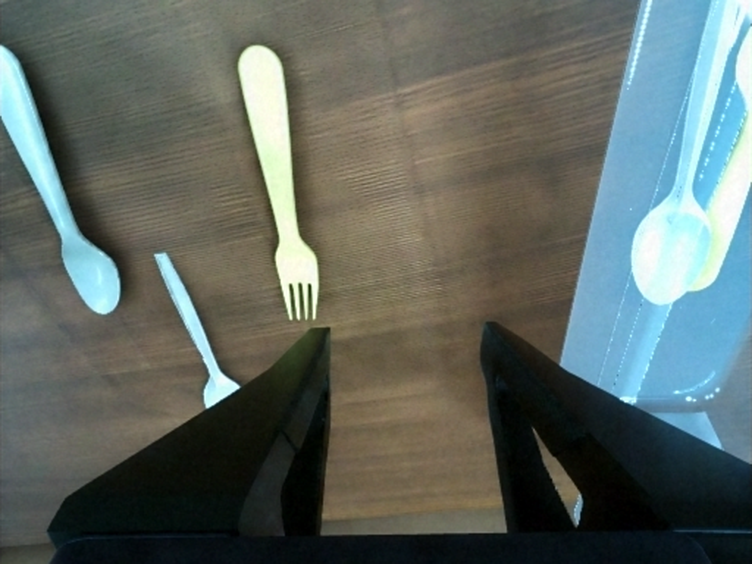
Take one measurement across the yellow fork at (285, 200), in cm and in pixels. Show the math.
Real span ≈ 15.3 cm
Opposite edges: (255, 45), (308, 312)
Apparent span = √((308 - 255)² + (312 - 45)²) = 272 px
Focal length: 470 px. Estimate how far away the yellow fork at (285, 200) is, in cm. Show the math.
Depth = focal length · real span / apparent span = 470 · 15.3 / 272 = 26.4 cm
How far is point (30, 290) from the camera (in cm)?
32.0
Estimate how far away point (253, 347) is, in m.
0.338
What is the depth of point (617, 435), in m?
0.068
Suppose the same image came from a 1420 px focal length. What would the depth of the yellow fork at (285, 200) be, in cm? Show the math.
Depth = focal length · real span / apparent span = 1420 · 15.3 / 272 = 79.9 cm
